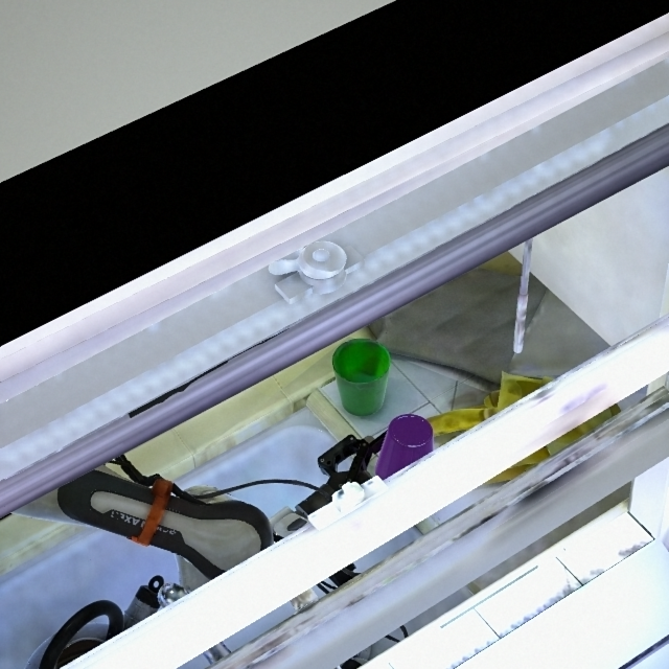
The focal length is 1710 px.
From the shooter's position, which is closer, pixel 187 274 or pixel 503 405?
pixel 187 274

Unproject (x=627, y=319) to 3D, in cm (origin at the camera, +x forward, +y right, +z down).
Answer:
(185.4, 31.8, -1.6)

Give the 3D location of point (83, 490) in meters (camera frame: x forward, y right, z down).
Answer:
(1.953, -0.287, 0.179)

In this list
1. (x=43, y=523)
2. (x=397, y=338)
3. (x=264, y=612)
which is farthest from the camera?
(x=397, y=338)

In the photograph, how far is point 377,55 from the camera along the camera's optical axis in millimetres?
913

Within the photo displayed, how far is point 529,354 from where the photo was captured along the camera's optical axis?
2316mm

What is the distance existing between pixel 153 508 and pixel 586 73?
863 millimetres

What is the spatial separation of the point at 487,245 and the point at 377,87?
0.425m

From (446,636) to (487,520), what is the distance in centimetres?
28.8

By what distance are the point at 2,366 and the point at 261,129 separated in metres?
0.325

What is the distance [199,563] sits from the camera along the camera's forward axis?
198.5cm

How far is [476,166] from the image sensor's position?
121.3cm

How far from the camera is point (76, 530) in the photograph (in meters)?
2.206

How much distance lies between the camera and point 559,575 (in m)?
1.802

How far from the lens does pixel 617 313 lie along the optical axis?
186.7 centimetres

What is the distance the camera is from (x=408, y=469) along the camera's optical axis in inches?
52.60

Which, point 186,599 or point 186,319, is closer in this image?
point 186,319

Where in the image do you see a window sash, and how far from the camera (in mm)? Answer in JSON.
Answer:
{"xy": [54, 415], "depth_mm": 1077}
